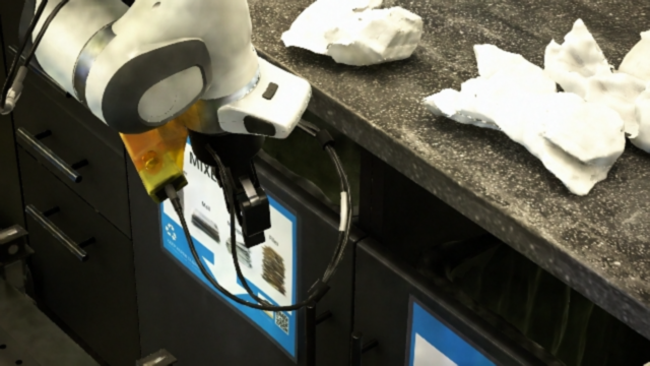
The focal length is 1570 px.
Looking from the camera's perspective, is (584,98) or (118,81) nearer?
(118,81)

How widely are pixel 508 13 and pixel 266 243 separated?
1.297 feet

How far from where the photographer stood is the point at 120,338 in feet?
7.681

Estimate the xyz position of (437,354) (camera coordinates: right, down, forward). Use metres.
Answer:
(0.120, 0.183, 1.677)

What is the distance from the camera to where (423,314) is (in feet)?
5.479

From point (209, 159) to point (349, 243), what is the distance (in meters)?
0.256

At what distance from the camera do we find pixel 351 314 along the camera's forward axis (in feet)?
5.870

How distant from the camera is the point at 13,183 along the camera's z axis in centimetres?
242.8

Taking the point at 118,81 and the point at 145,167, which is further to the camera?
the point at 145,167

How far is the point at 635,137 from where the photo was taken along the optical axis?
153.3cm

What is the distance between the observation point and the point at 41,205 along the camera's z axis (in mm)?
2384

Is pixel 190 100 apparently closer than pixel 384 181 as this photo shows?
Yes

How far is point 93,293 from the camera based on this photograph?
2.354 metres

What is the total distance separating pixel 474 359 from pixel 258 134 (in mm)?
344

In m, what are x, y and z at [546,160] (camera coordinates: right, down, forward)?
(0.211, -0.022, 1.491)

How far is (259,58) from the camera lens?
1515mm

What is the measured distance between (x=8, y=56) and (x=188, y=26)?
3.059ft
